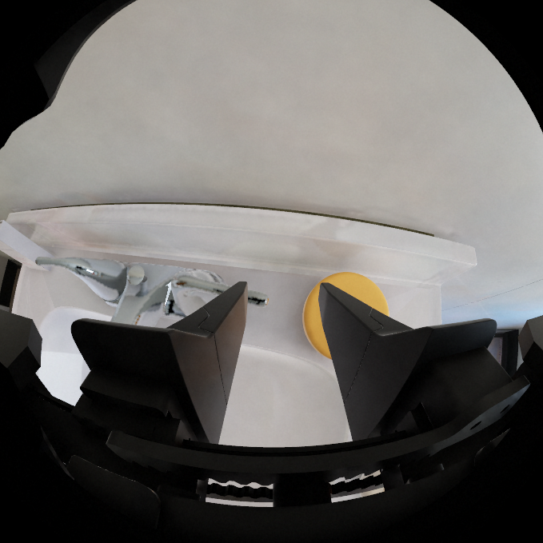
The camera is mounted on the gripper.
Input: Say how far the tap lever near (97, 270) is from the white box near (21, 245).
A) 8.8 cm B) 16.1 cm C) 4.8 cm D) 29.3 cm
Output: B
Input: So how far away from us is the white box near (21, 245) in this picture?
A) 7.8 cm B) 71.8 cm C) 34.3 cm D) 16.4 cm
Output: D
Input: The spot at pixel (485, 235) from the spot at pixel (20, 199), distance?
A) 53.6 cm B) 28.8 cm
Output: A
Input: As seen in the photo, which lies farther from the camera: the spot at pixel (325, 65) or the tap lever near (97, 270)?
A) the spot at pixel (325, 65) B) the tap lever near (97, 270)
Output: B
